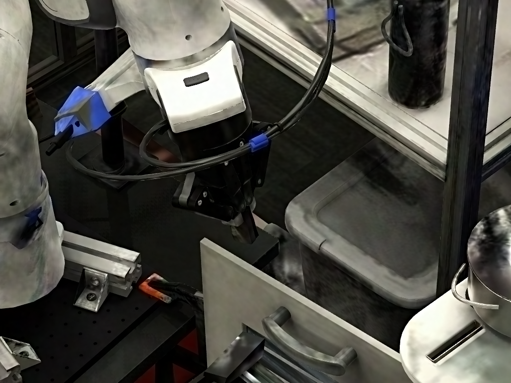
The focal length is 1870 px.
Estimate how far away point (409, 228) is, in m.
3.069
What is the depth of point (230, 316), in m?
1.805
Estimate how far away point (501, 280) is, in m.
1.504
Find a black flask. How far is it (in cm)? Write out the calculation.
Position in the image: (426, 68)
Edge pixels: (389, 52), (446, 55)
Size in pixels = √((446 − 389)² + (55 − 52)²) = 57 px
Actual size ≈ 8.2 cm
Depth = focal length × actual size ÷ size in pixels = 1870 × 8.2 ÷ 57 = 269.0 cm
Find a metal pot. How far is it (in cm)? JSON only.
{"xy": [487, 303], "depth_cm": 151.9}
